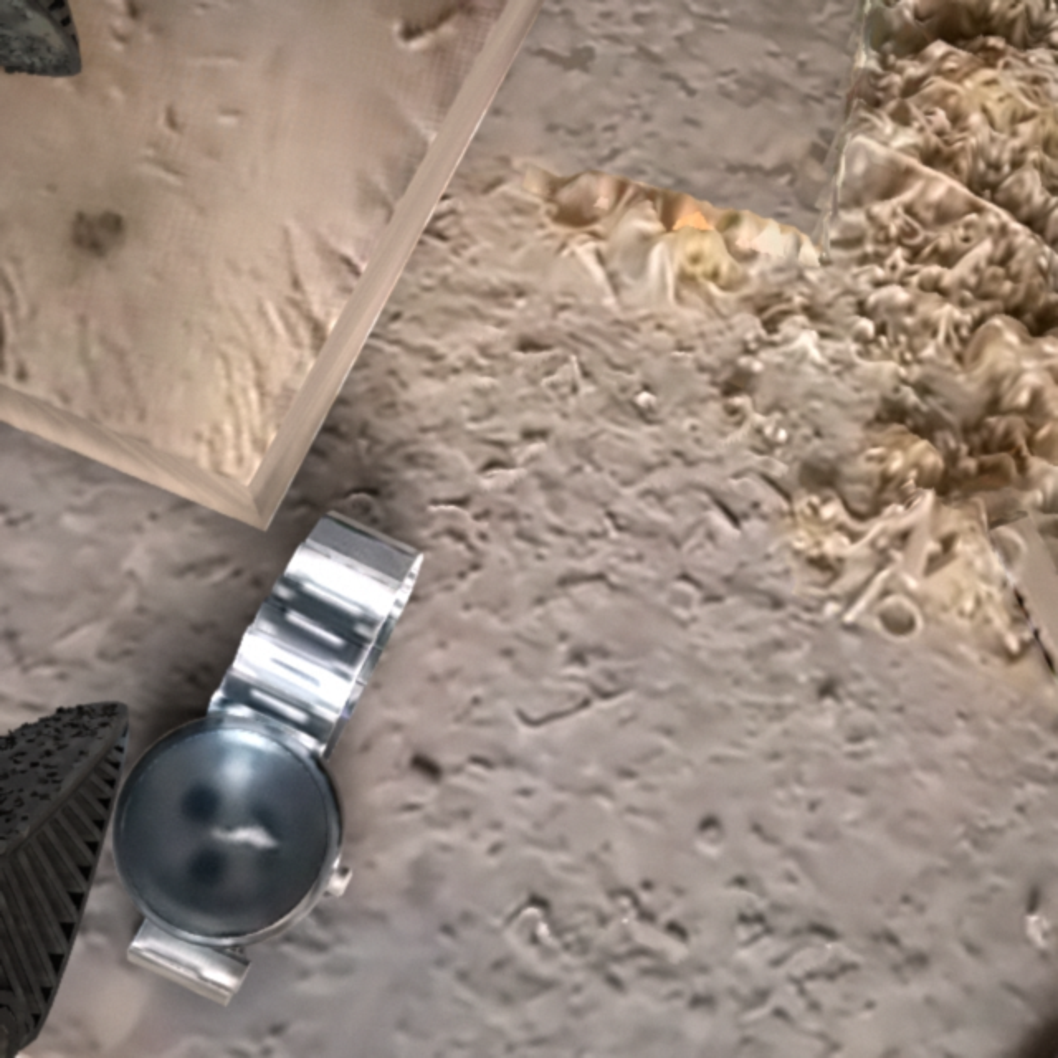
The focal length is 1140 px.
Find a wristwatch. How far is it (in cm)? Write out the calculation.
Position in the image: (222, 830)
Opposite edges: (166, 978), (378, 531)
Span in pixels = √((378 − 166)² + (978 − 531)²) = 495 px
Actual span ≈ 9.4 cm
Depth = focal length × actual span ÷ span in pixels = 1140 × 9.4 ÷ 495 = 21.6 cm
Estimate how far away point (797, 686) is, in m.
0.254
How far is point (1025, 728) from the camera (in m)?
0.257
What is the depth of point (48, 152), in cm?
23.1
